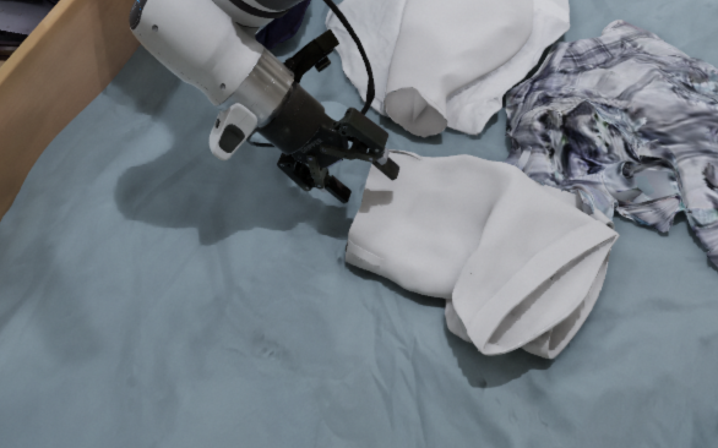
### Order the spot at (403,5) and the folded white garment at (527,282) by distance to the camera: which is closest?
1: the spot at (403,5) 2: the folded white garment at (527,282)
2

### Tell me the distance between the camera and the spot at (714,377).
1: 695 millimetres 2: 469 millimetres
1

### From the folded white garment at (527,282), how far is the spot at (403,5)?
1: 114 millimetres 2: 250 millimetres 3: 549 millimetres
3

